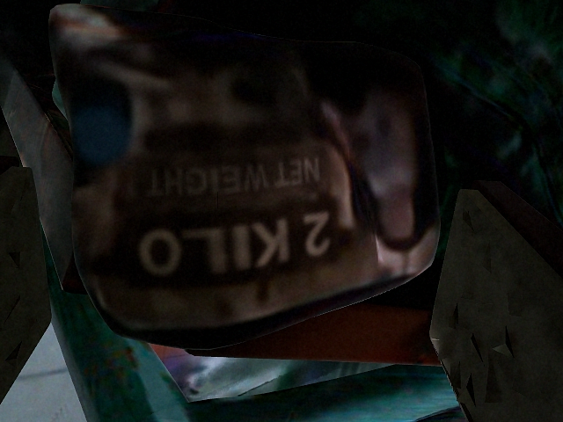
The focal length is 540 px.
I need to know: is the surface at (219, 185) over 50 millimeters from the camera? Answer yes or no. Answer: yes
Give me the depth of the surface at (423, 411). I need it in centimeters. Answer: roughly 44 centimeters
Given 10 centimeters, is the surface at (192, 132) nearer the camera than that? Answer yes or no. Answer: no
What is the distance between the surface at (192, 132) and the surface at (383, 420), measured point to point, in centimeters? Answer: roughly 36 centimeters
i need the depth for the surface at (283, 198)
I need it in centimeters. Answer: roughly 14 centimeters
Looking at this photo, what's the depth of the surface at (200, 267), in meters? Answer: roughly 0.13 meters
